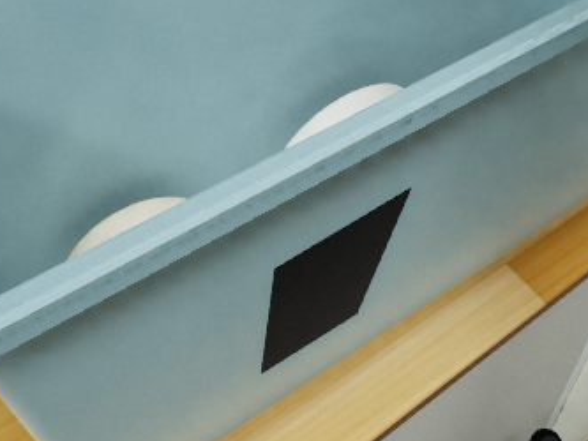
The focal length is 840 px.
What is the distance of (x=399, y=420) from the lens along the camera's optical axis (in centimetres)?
25.9

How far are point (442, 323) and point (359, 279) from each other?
0.226ft

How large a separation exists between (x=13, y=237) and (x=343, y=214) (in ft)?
0.334

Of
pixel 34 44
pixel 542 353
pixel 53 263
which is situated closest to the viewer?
pixel 34 44

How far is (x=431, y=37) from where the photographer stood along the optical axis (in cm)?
27.9

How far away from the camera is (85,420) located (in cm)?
18.4

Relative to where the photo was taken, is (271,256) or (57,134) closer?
(271,256)

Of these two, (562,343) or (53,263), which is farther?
(562,343)

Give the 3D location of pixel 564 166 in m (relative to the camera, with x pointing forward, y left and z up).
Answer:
(0.248, -0.082, 0.016)

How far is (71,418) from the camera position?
0.587 ft

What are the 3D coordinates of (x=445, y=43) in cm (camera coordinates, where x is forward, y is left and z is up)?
(28.5, -5.3, 6.2)

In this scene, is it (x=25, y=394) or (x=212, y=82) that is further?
(x=212, y=82)

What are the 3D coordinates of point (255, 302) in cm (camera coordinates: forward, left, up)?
(18.8, 0.8, -1.8)

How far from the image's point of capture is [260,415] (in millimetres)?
259

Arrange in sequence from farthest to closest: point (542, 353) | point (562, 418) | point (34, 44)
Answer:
point (562, 418) > point (542, 353) > point (34, 44)

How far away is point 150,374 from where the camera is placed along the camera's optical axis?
0.185 m

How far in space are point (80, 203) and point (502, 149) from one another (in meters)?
0.117

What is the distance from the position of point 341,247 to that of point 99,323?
6.0cm

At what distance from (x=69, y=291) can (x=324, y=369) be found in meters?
0.147

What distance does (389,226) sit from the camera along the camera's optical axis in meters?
0.200

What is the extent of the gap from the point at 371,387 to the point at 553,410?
0.684 ft

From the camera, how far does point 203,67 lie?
234 mm

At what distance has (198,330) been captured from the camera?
182 millimetres
